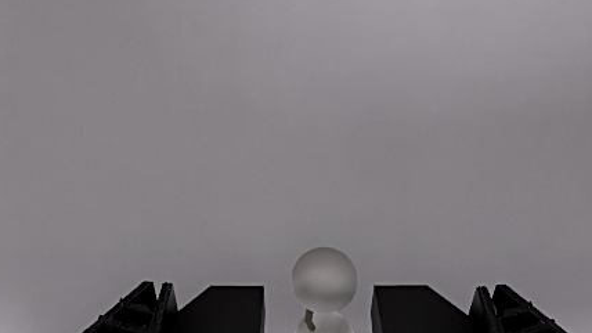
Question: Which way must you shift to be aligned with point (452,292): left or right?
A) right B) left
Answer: A) right

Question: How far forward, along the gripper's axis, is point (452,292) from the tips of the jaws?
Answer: 0.007m.

